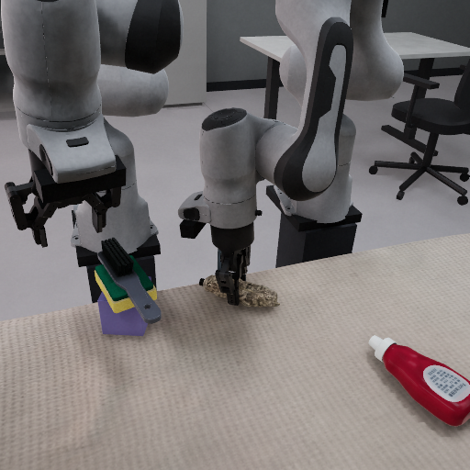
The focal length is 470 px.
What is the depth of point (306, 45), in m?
0.664
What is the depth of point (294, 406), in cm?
69.9
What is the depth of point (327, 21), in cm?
64.8
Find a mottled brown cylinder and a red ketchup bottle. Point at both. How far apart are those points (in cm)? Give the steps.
Mottled brown cylinder: at (253, 298), depth ≈ 85.9 cm
Red ketchup bottle: at (419, 368), depth ≈ 71.3 cm
Offset across the image ≈ 25.8 cm
Depth offset = 85.9 − 71.3 = 14.6 cm
Distance = √(offset across the image² + depth offset²) = √(25.8² + 14.6²) = 29.6 cm
